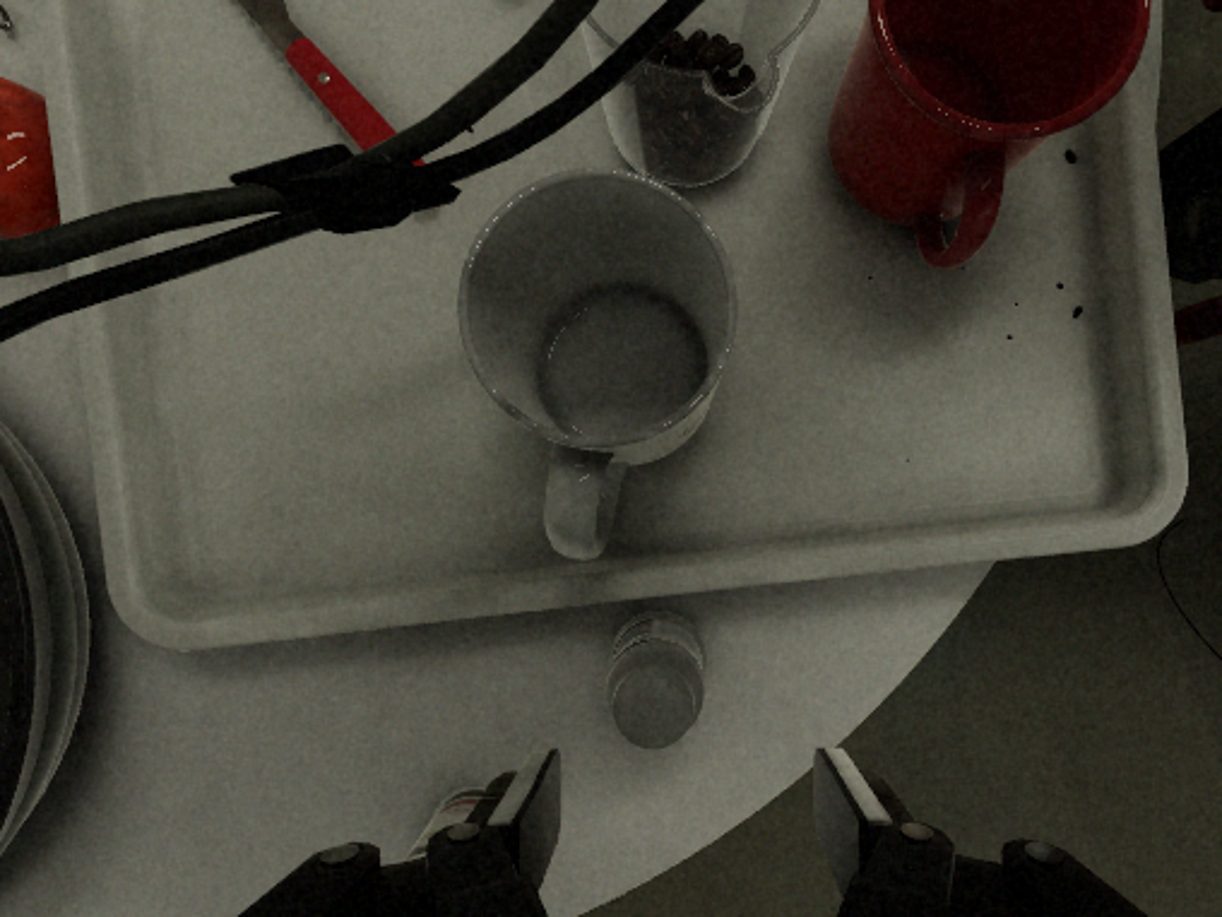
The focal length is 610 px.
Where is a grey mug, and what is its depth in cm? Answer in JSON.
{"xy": [612, 338], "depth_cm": 26.8}
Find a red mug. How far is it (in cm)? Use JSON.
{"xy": [982, 56], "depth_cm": 26.5}
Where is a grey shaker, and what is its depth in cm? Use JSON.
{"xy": [641, 643], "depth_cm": 23.4}
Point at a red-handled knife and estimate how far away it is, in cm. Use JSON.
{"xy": [366, 116], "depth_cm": 26.0}
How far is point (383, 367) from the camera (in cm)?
27.3
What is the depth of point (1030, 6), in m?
0.235
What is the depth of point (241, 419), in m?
0.272
